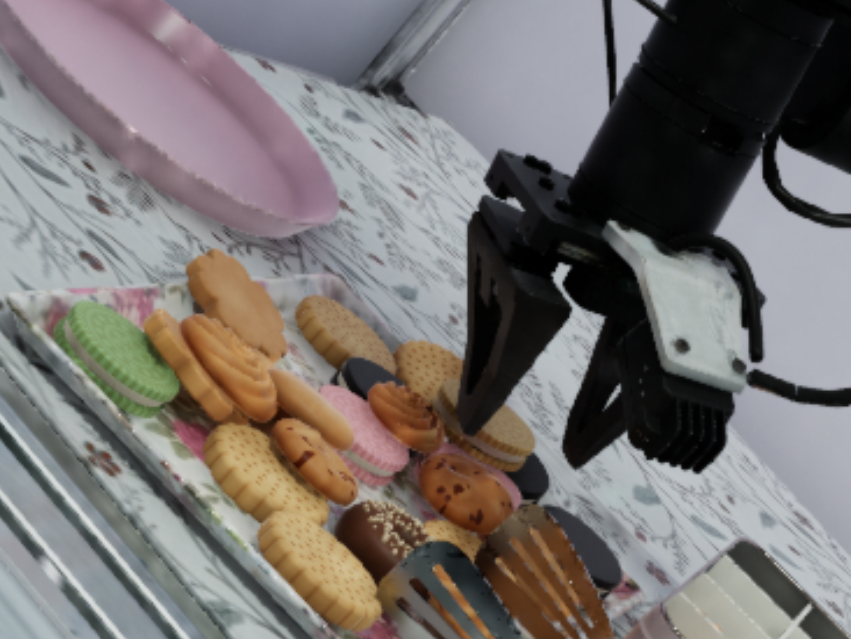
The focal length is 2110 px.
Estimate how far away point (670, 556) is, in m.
1.07
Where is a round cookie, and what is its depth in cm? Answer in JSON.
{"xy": [303, 400], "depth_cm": 78.8}
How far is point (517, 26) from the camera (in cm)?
141.3
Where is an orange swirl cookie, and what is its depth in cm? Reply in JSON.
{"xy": [403, 403], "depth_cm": 87.0}
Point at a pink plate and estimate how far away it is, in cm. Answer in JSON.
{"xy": [152, 98], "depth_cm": 100.0}
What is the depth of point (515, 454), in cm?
91.3
